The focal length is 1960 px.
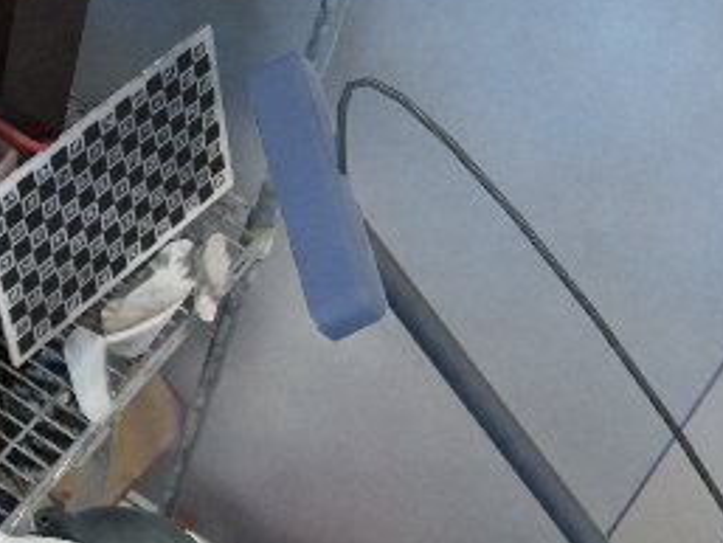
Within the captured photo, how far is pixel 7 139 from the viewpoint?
5.303ft

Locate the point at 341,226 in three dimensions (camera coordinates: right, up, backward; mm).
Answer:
(-11, 23, -1013)

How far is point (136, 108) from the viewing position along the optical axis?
67.53 inches

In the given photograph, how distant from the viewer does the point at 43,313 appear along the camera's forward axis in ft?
5.682

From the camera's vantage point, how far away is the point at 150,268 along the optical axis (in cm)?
183.0

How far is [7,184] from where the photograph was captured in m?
1.617

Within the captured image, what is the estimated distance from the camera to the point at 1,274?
1.661m

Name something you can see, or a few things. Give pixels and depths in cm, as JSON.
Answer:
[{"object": "calibration board", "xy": [97, 206], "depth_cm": 172.9}]

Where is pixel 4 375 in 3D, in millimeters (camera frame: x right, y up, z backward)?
(-347, -102, -1888)

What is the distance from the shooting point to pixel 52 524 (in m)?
0.932

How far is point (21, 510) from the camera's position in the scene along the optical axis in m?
1.645
